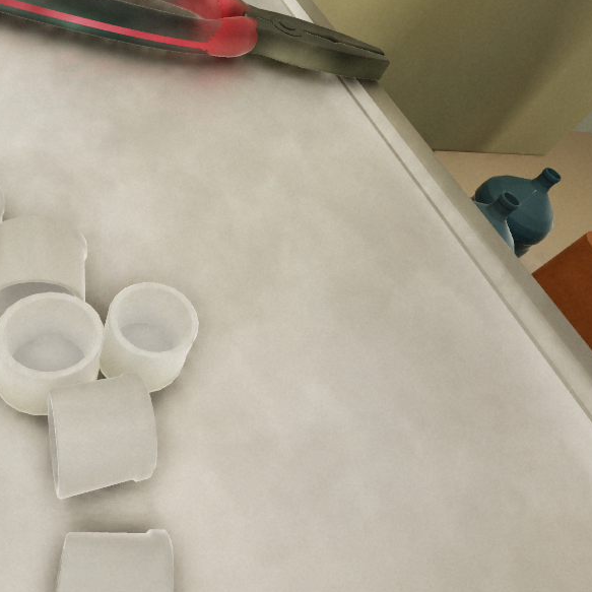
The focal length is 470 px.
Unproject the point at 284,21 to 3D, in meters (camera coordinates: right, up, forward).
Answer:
(-0.006, 0.132, 0.216)

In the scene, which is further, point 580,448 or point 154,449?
point 580,448

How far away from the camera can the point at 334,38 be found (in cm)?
23.3

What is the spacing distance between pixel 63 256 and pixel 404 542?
101mm

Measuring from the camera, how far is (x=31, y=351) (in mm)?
98

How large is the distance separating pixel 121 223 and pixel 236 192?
0.144 feet

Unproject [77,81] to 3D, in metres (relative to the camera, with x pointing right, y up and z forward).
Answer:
(-0.077, 0.076, 0.156)

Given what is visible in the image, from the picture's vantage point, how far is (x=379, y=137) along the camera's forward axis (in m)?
0.226

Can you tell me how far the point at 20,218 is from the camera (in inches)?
3.70

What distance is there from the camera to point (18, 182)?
0.122 m

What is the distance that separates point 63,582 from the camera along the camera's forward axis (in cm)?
6.6

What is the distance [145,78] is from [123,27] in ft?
0.065

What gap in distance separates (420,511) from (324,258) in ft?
0.259

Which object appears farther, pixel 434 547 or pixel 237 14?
pixel 237 14

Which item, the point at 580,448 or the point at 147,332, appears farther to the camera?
the point at 580,448

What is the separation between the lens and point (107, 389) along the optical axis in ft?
0.278

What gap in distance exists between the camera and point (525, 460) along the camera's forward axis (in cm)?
14.6

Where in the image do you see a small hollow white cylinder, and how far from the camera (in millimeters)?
(28, 331), 96 millimeters
